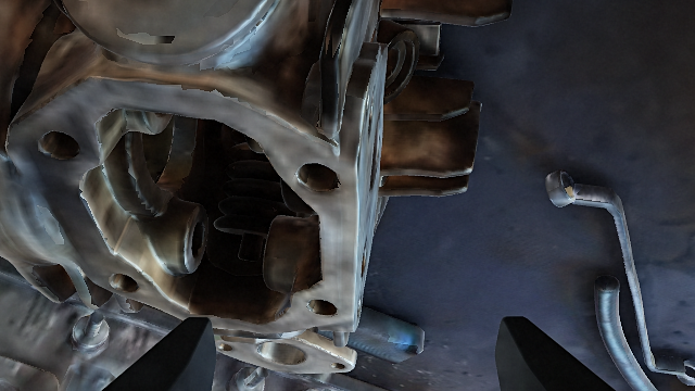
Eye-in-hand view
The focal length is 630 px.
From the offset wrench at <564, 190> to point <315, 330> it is 0.113 m.
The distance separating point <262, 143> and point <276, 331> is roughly 0.067 m.
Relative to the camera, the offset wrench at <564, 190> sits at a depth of 0.225 m.
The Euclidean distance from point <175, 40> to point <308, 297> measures 0.069 m.
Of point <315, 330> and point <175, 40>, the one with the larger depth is point <315, 330>.
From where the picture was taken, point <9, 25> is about 0.118 m away.
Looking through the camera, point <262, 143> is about 0.109 m away.
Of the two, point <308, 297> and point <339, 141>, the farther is point <308, 297>.
